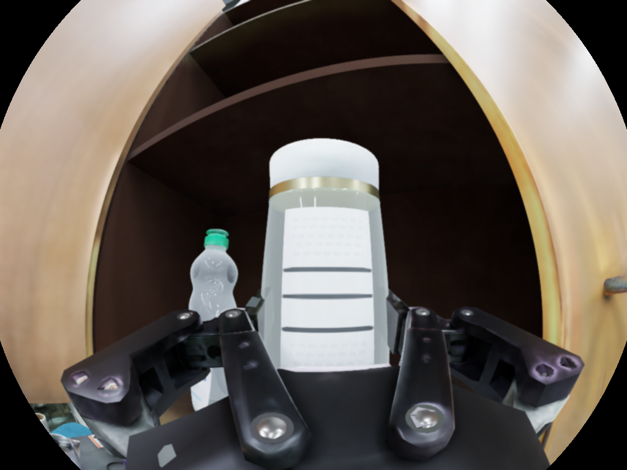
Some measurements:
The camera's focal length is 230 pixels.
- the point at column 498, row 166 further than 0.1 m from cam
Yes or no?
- yes
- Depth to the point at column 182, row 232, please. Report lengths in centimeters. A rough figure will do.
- 39 cm
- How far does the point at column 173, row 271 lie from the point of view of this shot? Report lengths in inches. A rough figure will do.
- 14 in
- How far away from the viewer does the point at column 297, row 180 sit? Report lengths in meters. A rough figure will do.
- 0.11 m
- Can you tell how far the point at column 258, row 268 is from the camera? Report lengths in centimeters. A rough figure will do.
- 44 cm
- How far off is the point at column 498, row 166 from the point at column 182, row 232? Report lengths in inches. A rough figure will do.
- 23 in
